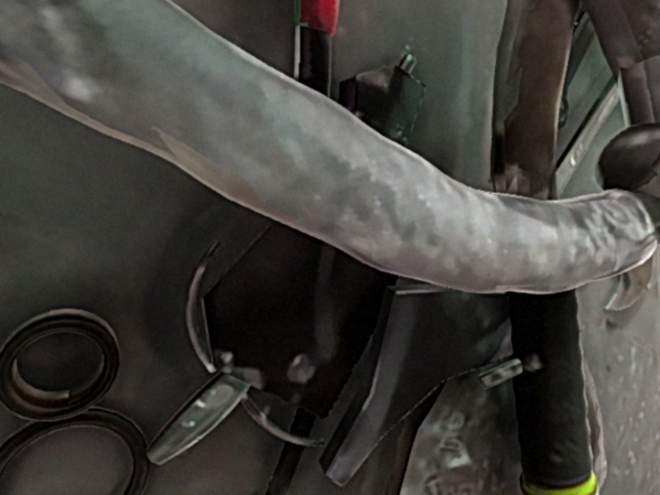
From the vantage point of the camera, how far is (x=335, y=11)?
188 mm

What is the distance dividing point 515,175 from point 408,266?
0.274ft

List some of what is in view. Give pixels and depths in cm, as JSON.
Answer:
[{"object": "black bracket", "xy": [299, 337], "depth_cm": 19.2}]

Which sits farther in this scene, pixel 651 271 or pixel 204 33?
pixel 651 271

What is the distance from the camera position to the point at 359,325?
7.88 inches

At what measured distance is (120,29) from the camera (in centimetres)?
9.5

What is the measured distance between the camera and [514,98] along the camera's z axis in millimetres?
180

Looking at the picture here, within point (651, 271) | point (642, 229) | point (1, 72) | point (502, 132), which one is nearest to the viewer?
point (1, 72)

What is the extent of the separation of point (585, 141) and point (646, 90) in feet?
0.31

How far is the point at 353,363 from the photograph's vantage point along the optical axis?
0.660 feet

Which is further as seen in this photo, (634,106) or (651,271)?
(651,271)

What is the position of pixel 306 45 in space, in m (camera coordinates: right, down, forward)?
(-0.007, -0.074, 0.188)

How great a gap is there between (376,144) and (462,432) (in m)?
0.14

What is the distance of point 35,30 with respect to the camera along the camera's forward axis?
9.3 cm

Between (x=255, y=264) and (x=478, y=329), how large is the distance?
3.44 inches

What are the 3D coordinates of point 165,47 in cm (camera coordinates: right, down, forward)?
(-2.8, -3.6, 9.8)

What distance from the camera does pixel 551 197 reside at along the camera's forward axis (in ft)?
0.61

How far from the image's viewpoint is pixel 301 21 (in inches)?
7.34
